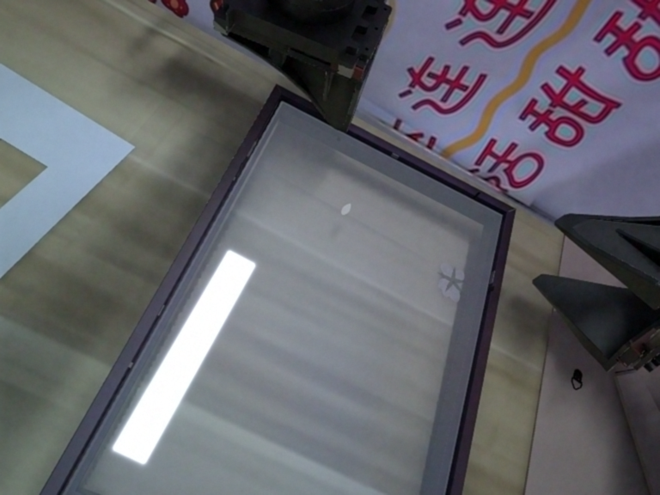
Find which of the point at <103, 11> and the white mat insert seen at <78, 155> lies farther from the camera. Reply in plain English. The point at <103, 11>.
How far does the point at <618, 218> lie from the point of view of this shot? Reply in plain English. It's about 0.290 m away.
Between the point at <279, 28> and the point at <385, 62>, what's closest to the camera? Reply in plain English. Should be the point at <279, 28>.
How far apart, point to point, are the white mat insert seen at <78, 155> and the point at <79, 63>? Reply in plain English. Looks like 0.093 m.
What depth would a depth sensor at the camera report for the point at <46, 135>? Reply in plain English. I'd say 0.330 m.
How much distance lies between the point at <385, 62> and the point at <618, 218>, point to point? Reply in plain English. My estimate is 0.228 m.
